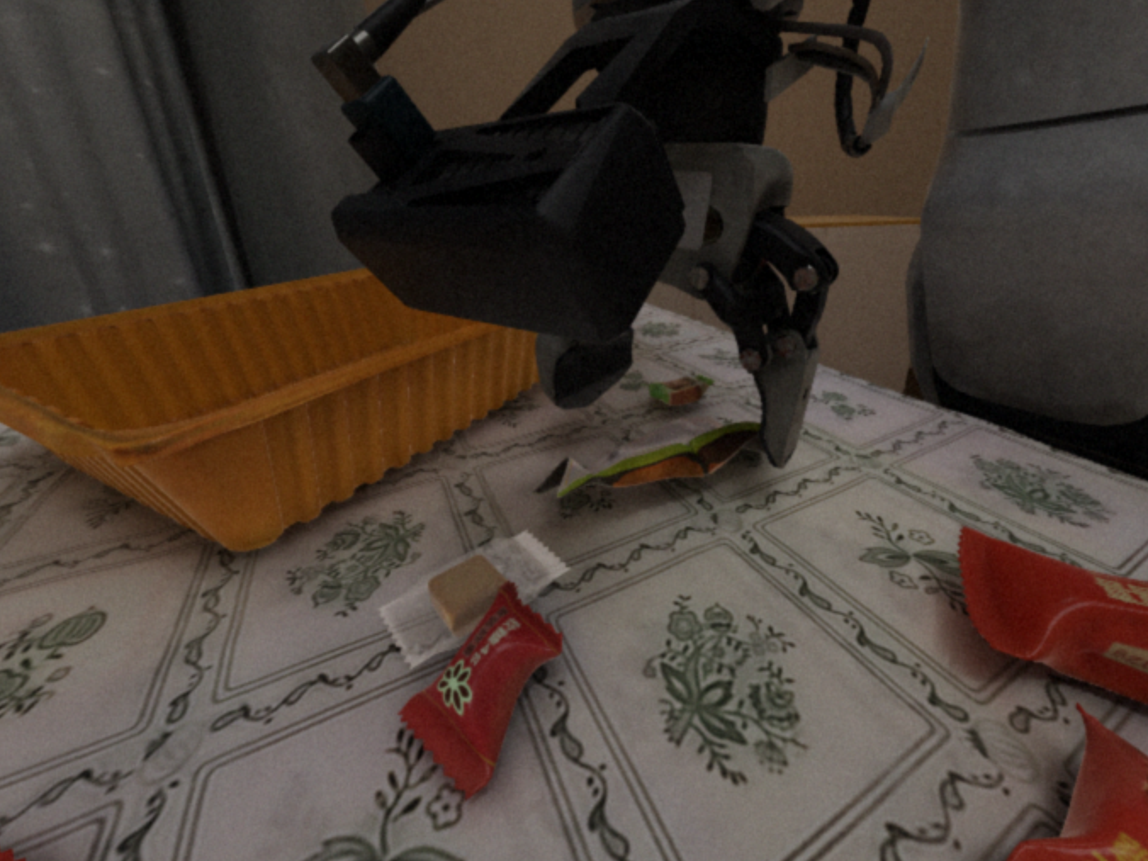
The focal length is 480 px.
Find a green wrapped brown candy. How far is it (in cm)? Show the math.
Pixel: (680, 386)
Endpoints: (650, 396), (709, 386)
Size in pixels = sqrt((709 - 650)**2 + (396 - 386)**2) = 60 px
Real size ~ 3.8 cm
Distance from the camera = focal length * real size / size in pixels = 480 * 3.8 / 60 = 30.4 cm
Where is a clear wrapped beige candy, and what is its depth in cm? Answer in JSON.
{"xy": [445, 607], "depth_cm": 13.7}
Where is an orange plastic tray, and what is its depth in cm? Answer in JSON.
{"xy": [294, 374], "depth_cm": 34.0}
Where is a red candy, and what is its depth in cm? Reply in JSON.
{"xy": [466, 749], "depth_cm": 11.2}
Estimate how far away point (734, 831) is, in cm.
10.1
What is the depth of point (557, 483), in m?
0.202
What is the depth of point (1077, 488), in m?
0.210
